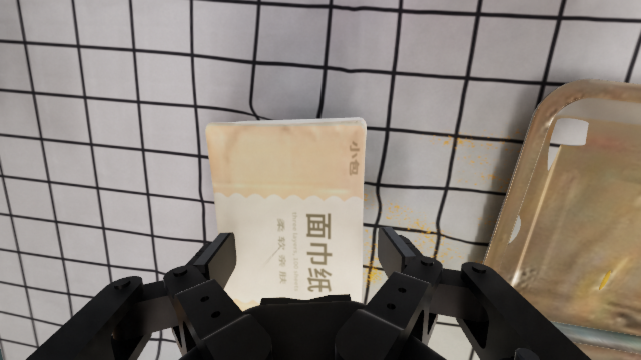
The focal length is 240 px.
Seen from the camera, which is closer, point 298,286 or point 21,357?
point 298,286

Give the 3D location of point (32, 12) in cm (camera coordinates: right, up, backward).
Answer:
(-22.4, 13.0, -18.9)

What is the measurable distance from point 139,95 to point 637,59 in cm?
34.2

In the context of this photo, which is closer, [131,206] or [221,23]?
[221,23]

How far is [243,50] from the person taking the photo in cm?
17.6

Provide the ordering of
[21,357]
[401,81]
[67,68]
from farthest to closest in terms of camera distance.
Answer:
[21,357] → [67,68] → [401,81]

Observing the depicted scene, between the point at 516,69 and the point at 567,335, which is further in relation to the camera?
the point at 567,335

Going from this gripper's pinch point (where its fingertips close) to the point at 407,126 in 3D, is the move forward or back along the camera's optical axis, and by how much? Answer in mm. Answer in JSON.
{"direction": "forward", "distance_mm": 22}

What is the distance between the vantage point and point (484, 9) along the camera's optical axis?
0.504ft

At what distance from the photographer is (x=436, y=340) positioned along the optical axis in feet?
0.68

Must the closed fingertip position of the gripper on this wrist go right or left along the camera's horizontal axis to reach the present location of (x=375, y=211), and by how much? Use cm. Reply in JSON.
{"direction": "right", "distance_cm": 5.0}

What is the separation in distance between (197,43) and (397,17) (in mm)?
142

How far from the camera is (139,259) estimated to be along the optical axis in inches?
8.88

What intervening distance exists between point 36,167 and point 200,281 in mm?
249

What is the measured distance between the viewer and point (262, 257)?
0.15 meters

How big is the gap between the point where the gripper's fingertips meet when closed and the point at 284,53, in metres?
0.13

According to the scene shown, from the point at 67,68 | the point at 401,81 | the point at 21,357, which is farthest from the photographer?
the point at 21,357

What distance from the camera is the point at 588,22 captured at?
149 mm

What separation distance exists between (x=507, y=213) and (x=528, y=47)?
108 millimetres

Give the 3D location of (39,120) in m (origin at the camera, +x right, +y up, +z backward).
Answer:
(-0.240, 0.051, -0.208)

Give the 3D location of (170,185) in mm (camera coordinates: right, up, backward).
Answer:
(-127, -5, -206)

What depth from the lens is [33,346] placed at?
0.27 metres

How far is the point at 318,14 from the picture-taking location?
16.5cm

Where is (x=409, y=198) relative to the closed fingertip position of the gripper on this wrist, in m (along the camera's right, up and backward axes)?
(0.075, 0.024, -0.031)

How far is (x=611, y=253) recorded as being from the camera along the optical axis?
174 millimetres

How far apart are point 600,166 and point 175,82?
0.31m

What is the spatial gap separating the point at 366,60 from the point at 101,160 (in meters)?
0.23
